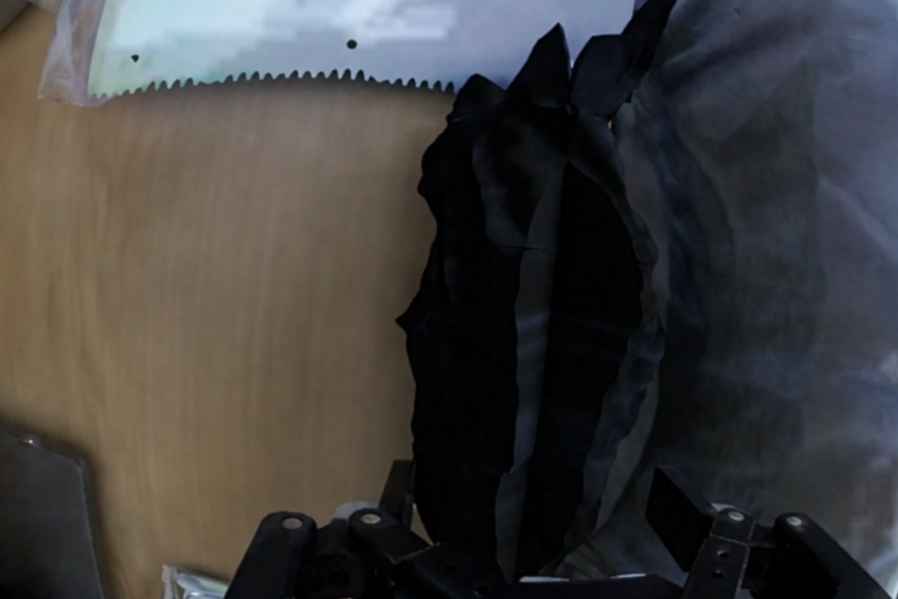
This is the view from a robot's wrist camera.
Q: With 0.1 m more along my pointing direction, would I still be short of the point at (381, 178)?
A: No
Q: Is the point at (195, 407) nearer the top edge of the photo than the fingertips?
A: Yes
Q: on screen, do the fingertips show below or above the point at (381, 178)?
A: Below
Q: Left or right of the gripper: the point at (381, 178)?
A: Left
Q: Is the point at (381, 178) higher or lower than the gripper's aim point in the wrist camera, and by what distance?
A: Up: 0.120 m
